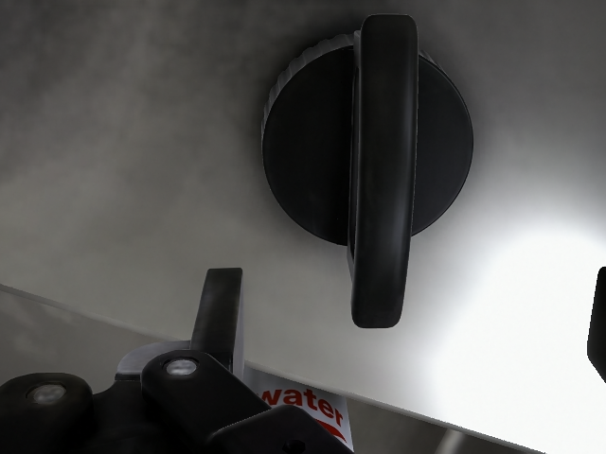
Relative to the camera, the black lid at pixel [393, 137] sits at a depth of 20.5 centimeters.
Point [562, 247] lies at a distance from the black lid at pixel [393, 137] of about 11.7 centimeters.
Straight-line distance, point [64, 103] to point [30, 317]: 34.6 centimeters.
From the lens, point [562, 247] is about 29.1 centimeters away.
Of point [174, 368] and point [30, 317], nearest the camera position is point [174, 368].
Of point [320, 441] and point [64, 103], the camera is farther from point [64, 103].
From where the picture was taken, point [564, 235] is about 28.9 centimeters away.
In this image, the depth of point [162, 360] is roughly 11.9 centimeters.
